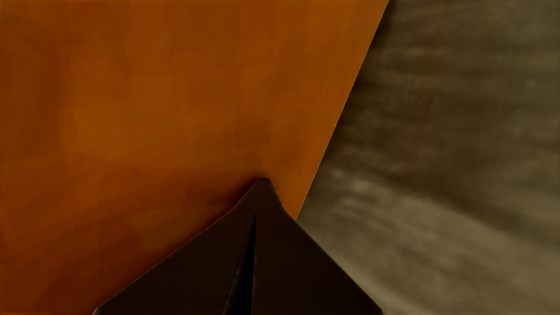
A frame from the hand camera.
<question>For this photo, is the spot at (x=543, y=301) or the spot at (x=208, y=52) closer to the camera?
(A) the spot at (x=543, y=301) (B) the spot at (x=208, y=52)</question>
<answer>(B) the spot at (x=208, y=52)</answer>
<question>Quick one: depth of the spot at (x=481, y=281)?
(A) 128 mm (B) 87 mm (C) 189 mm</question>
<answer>(A) 128 mm</answer>
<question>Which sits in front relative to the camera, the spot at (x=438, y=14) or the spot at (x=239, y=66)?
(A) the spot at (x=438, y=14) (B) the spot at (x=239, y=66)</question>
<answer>(B) the spot at (x=239, y=66)</answer>
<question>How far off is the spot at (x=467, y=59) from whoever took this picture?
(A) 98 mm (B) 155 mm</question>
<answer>(B) 155 mm</answer>
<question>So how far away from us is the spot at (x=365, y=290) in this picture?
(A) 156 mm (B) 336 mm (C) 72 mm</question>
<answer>(A) 156 mm</answer>
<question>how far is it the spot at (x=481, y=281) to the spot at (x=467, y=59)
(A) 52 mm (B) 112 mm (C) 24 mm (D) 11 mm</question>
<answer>(B) 112 mm</answer>
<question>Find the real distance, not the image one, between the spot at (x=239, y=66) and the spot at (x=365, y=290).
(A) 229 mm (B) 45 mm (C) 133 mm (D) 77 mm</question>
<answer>(C) 133 mm</answer>
